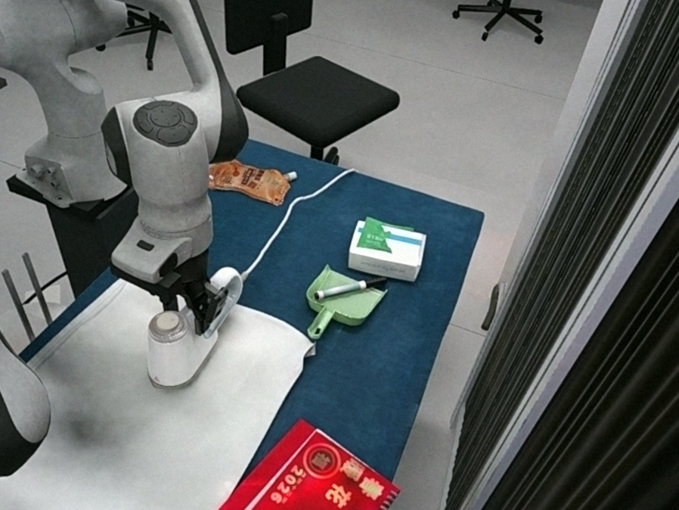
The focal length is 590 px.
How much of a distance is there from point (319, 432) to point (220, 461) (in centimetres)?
14.3

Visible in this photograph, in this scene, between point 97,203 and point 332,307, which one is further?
point 97,203

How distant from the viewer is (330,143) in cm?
187.8

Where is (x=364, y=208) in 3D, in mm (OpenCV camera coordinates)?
(52, -99, 1254)

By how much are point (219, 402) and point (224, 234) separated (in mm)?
385

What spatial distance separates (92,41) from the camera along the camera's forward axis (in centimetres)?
99.7

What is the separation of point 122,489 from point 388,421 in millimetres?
379

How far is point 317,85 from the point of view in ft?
6.73

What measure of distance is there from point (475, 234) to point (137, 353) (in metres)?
0.69

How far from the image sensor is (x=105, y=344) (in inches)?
36.55

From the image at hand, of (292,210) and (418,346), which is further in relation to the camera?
(292,210)

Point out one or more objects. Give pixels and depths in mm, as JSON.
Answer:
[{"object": "green dustpan", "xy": [337, 306], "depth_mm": 1043}, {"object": "white box", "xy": [406, 268], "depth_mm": 1089}, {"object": "orange drink pouch", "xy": [221, 178], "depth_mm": 1265}, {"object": "green packet", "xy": [374, 241], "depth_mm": 1115}]

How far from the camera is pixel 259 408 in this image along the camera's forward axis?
87.5cm

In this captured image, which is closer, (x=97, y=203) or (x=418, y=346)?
(x=418, y=346)

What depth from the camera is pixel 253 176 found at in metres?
1.28

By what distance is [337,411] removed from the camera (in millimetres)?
893

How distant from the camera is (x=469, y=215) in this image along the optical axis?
126.9cm

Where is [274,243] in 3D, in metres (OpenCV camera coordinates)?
(-0.128, -0.023, 1.150)
